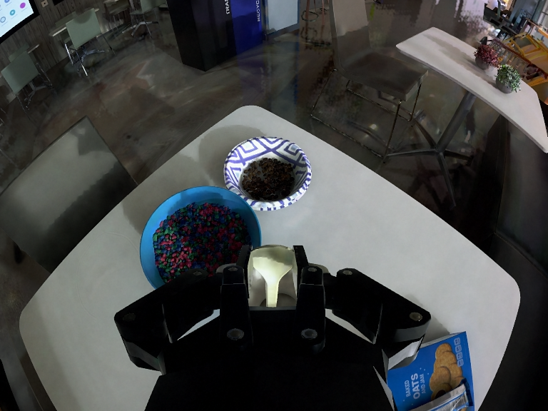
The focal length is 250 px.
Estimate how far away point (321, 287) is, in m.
0.108
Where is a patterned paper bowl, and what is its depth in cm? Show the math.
Position in the image: (248, 153)
Endpoints: (224, 172), (310, 172)
Size in the image = 310 - 224 = 86 px
True size ≈ 14.4 cm
Distance from the camera = focal length · true size / size in the image = 250 · 14.4 / 86 = 41.9 cm
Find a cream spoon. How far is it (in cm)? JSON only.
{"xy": [270, 258], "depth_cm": 18.7}
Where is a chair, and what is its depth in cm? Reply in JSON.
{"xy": [402, 76], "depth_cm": 117.8}
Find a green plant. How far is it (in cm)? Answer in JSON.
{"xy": [505, 83], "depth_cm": 64.6}
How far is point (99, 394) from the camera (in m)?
0.255
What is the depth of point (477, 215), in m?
0.999
